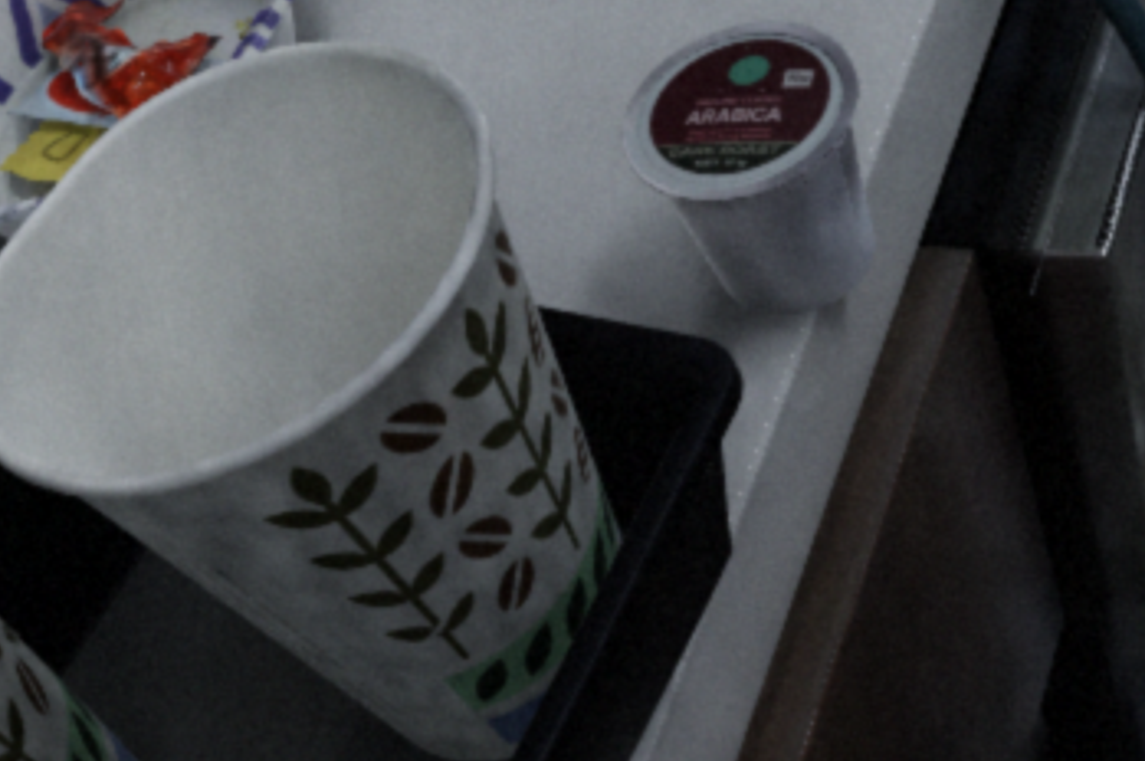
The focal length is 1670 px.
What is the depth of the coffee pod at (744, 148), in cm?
35.1
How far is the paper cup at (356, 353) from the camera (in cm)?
25.9
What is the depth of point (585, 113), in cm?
43.0
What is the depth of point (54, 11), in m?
0.51
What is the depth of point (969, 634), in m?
0.46
